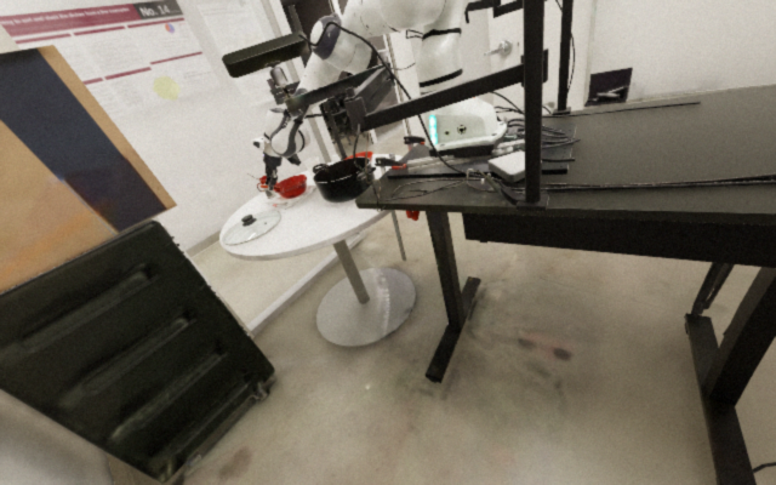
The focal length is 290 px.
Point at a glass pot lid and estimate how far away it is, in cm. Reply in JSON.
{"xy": [247, 233], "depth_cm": 111.2}
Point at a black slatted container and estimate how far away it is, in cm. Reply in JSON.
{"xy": [100, 331], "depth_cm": 88.2}
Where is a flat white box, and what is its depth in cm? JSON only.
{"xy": [514, 172], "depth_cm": 62.0}
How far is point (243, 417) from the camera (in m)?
1.325
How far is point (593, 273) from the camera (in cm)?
145.3
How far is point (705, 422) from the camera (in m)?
0.889
